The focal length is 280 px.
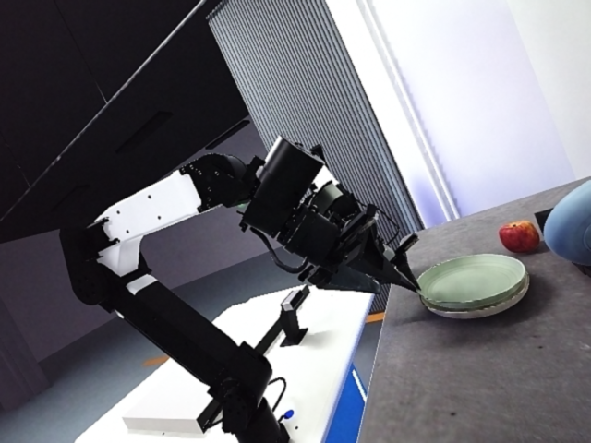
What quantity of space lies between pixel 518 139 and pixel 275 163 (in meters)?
1.707

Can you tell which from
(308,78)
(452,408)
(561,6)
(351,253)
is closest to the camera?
(351,253)

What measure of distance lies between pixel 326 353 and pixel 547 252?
0.525 m

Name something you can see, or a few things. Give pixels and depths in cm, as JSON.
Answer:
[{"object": "red apple", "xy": [524, 237], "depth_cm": 62.3}, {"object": "green plate", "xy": [492, 269], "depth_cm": 59.1}]

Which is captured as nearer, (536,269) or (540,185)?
(536,269)

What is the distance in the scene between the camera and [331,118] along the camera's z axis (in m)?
1.934

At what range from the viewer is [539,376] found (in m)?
0.358

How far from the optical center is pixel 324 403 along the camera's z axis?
47.5cm

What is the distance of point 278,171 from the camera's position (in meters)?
0.303

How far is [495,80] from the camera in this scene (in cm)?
144.6

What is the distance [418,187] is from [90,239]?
5.594ft

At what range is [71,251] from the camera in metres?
0.393

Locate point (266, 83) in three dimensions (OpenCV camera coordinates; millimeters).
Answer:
(-213, -1009, 2053)

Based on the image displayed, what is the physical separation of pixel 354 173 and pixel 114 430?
1.767 meters

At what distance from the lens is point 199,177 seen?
332 millimetres

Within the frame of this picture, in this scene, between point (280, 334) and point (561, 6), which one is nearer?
point (280, 334)

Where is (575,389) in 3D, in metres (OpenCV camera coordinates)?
(0.324, 0.194, 0.325)

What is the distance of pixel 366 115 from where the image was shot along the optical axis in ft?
6.049
